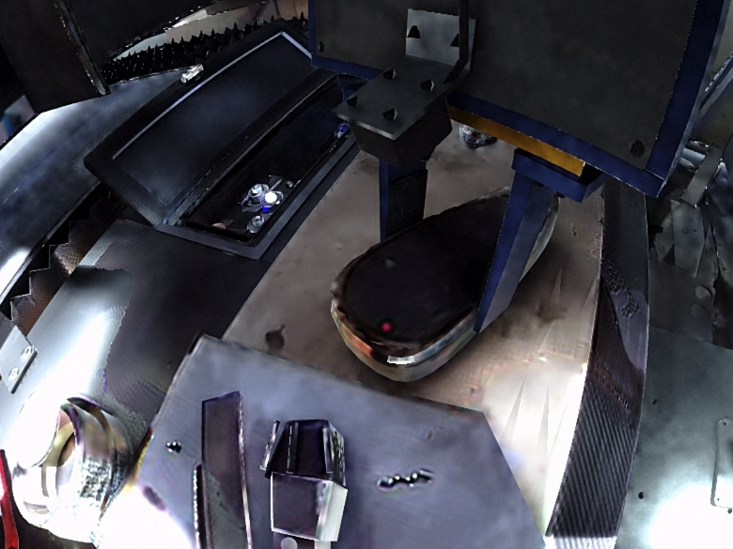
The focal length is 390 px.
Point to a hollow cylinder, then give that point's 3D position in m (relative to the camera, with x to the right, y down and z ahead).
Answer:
(93,440), at (-0.161, 0.093, 0.172)

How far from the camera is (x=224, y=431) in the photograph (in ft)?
0.585

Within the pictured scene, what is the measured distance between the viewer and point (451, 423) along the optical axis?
0.548 feet

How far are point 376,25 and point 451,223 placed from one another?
4.19 inches

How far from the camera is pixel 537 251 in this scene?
19.7 cm

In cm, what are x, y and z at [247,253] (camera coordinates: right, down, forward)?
(-9.3, -1.6, 29.2)

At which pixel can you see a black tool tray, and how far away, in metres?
(294, 145), 0.493 metres

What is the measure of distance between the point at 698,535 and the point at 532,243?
2.258 feet

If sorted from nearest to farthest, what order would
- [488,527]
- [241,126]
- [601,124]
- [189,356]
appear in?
[601,124] → [488,527] → [189,356] → [241,126]

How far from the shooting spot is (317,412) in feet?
0.597

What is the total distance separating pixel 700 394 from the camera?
516mm

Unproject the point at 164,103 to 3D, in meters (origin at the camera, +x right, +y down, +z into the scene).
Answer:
(-0.232, -0.195, 0.373)

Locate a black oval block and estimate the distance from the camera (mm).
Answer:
(409, 328), 162 mm

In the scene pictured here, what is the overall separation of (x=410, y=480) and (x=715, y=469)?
27.41 inches

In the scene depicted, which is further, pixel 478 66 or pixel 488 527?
pixel 488 527

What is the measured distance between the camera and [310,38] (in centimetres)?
15.3

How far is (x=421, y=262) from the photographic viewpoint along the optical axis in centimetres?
18.0

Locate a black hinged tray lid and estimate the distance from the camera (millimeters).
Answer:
(149, 152), 361 millimeters

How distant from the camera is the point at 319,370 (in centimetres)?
19.6

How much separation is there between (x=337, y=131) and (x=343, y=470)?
466mm

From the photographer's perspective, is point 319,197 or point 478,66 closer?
point 478,66
